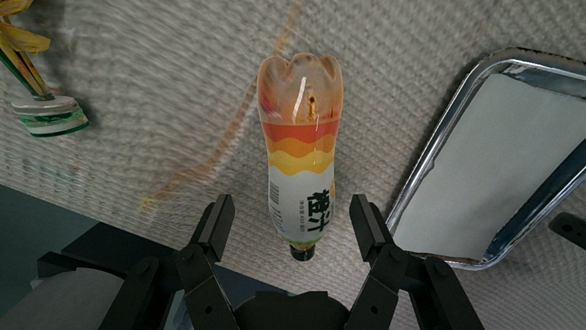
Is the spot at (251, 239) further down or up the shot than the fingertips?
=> Down.
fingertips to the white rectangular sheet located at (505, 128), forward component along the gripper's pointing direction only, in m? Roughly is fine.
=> 0.08
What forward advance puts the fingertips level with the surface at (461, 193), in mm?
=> 63
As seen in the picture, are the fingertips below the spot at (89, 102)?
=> Yes.
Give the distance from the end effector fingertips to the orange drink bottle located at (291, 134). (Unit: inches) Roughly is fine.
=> 2
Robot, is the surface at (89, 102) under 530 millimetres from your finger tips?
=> Yes.
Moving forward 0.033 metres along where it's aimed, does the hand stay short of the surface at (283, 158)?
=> No.
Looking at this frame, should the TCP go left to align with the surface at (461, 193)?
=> No.
